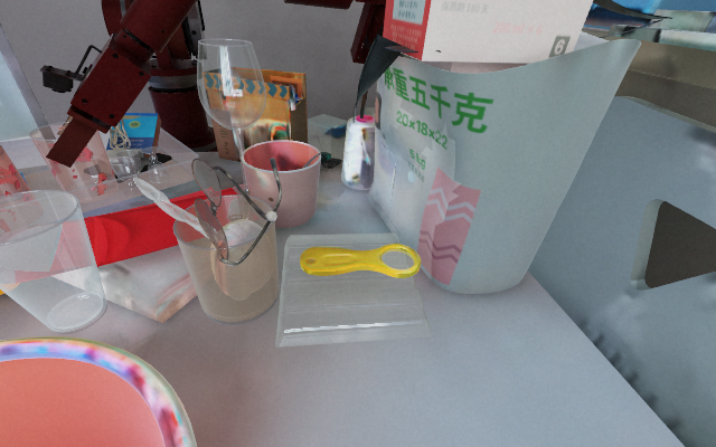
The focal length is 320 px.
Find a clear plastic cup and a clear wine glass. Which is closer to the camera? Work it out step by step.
Clear plastic cup: pixel (64, 260), depth ≈ 23.9 cm
Clear wine glass: pixel (232, 64), depth ≈ 35.5 cm
Comparison: 23.9 < 35.5
Answer: clear plastic cup
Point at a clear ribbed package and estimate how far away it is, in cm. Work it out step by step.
Position in the image: (320, 308)
Edges: (280, 291), (413, 282)
Apparent size = √((413 − 280)² + (291 − 282)²) = 133 px
Real size ≈ 13.5 cm
Depth = focal length × real size / apparent size = 320 × 13.5 / 133 = 32.5 cm
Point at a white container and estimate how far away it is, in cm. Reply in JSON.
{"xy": [508, 133], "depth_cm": 25.2}
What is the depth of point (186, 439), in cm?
11.3
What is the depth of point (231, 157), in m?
0.57
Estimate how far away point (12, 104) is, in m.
1.03
